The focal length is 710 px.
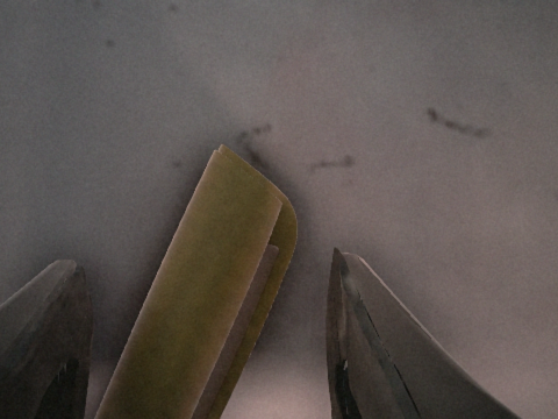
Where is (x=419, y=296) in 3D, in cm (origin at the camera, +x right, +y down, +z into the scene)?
(2.2, 1.4, 11.3)

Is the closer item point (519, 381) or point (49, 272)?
point (49, 272)

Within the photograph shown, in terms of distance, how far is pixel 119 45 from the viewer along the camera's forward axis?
106 mm

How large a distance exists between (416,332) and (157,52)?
0.058 metres

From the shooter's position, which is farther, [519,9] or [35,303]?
[519,9]

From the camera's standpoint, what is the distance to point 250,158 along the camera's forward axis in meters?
0.109

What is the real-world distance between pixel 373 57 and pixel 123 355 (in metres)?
0.058

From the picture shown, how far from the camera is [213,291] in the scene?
3.86 inches

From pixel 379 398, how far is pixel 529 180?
0.056m

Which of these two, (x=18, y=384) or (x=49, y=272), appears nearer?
(x=18, y=384)

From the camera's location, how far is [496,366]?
0.115 meters

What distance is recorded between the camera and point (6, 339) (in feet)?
0.241

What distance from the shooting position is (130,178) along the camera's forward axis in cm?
10.9

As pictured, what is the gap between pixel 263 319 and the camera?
4.17 inches

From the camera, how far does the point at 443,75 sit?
0.357 feet

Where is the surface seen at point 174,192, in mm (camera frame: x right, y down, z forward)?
(-16, -3, 109)

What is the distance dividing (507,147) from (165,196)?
0.053 metres

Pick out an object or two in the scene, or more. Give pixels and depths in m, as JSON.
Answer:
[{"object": "mustard brown pen cap", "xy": [197, 321], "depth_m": 0.098}]
